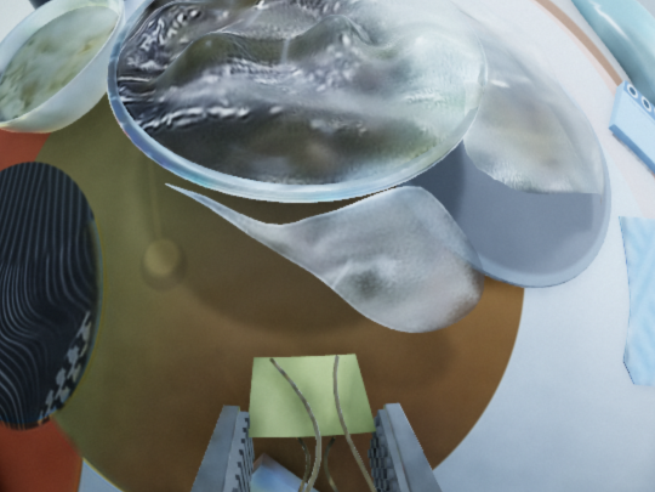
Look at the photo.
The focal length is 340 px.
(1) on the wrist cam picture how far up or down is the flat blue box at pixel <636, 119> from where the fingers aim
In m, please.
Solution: Roughly 0.139 metres up.
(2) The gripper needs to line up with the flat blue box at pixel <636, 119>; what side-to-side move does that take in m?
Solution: Maybe 0.299 metres right.
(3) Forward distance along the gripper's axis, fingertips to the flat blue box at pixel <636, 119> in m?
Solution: Still 0.134 metres.
